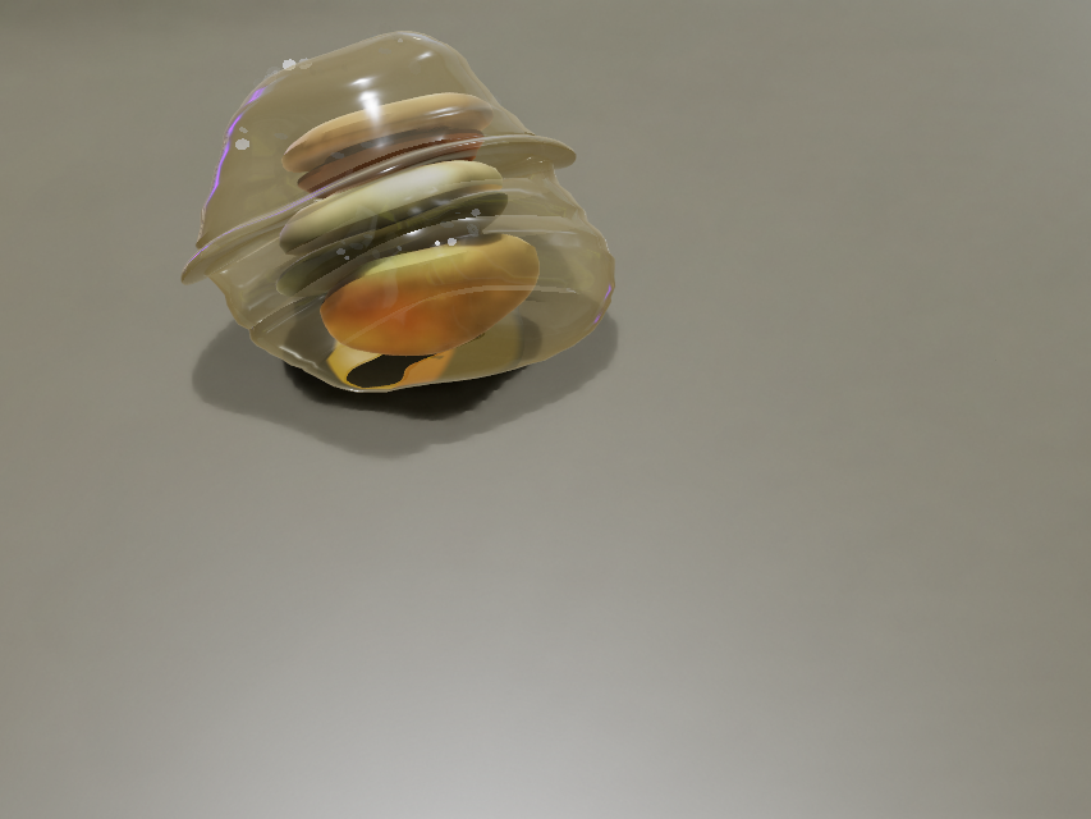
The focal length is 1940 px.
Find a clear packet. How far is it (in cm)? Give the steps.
Location: (321, 223)
Opposite edges: (243, 103), (549, 358)
Span in pixels = √((549 - 243)² + (358 - 103)²) = 398 px
Physical span ≈ 4.5 cm
Depth = focal length · physical span / span in pixels = 1940 · 4.5 / 398 = 21.9 cm
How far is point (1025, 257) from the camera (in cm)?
24.0
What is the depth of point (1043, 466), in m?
0.217
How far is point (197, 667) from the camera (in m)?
0.202
